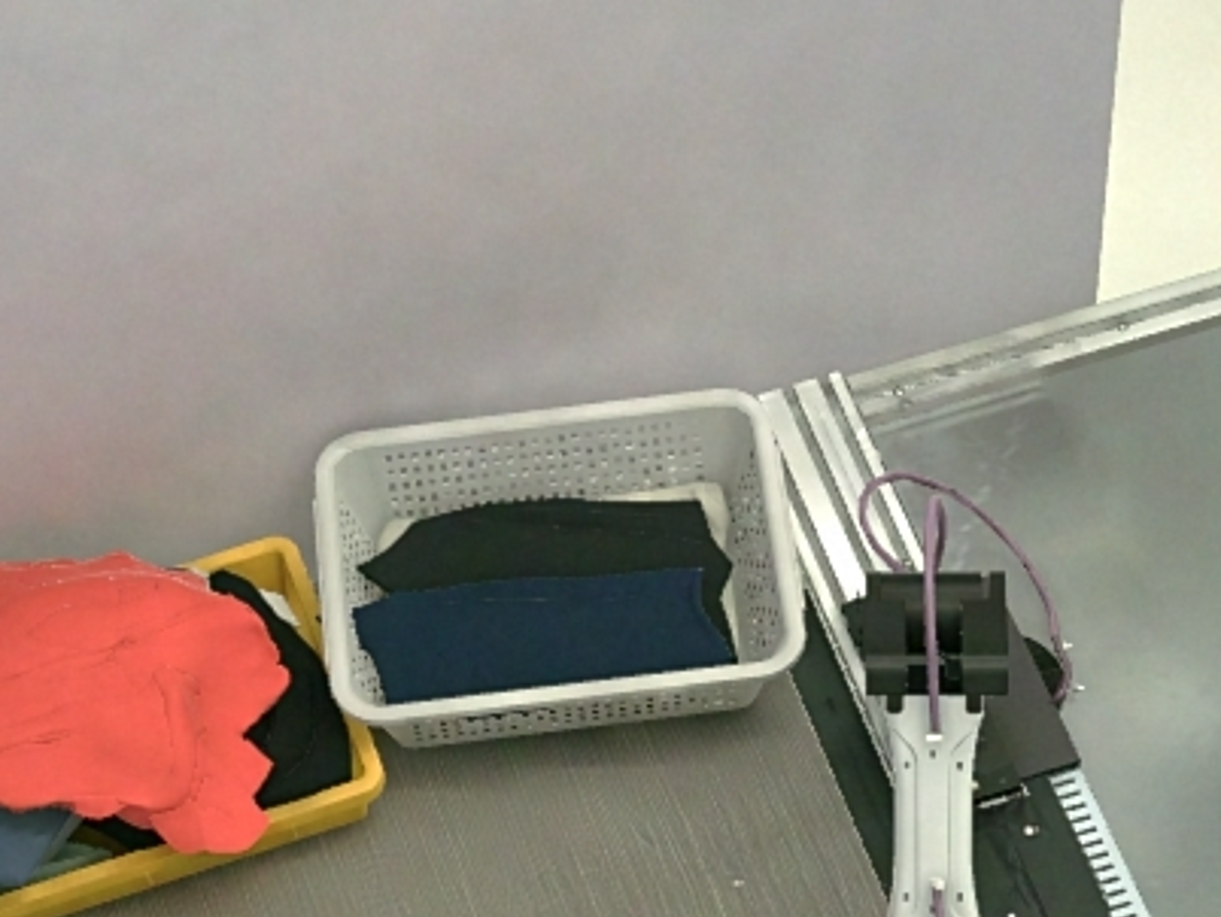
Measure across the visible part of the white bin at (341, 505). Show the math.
True span ≈ 35.7 cm
Edges: (319, 598), (795, 540)
Span in pixels = √((795 − 319)² + (598 − 540)²) = 480 px
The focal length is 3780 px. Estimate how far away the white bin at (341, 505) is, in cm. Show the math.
Distance from the camera = focal length × true span ÷ span in pixels = 3780 × 35.7 ÷ 480 = 281.1 cm
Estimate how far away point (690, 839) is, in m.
2.798
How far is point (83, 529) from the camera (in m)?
2.913
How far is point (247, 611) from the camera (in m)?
2.795
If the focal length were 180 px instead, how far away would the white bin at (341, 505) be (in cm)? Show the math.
Distance from the camera = focal length × true span ÷ span in pixels = 180 × 35.7 ÷ 480 = 13.4 cm
